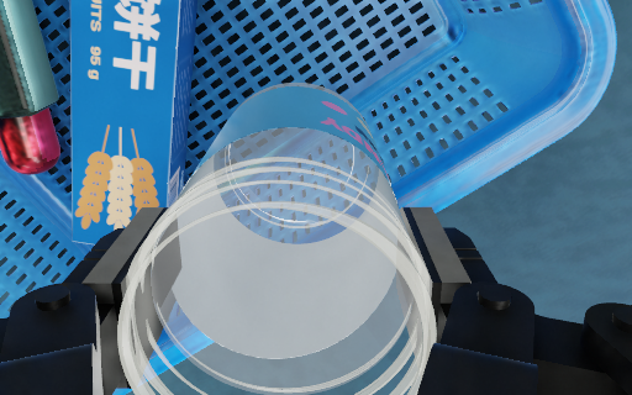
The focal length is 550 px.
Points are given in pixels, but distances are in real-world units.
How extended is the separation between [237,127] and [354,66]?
0.205 m

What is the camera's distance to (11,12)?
280 millimetres

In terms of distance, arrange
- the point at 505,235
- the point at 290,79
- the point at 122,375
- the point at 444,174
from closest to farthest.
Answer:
the point at 122,375 → the point at 444,174 → the point at 290,79 → the point at 505,235

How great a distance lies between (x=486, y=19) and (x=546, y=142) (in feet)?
0.265

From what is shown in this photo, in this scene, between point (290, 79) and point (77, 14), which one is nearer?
point (77, 14)

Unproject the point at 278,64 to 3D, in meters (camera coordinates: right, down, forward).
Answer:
(-0.022, -0.077, 0.319)

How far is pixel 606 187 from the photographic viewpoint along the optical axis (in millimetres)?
356

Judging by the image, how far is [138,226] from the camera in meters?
0.114

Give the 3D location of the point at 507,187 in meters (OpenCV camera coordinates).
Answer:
(0.124, -0.007, 0.355)

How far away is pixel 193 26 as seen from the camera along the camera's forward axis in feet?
0.995

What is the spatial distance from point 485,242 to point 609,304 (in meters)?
0.295

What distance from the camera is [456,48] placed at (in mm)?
308

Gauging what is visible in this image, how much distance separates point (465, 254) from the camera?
0.110m

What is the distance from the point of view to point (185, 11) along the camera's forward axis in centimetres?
27.9

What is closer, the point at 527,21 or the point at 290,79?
the point at 527,21

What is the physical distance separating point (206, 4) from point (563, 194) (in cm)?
25.2

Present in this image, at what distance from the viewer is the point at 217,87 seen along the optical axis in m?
0.325
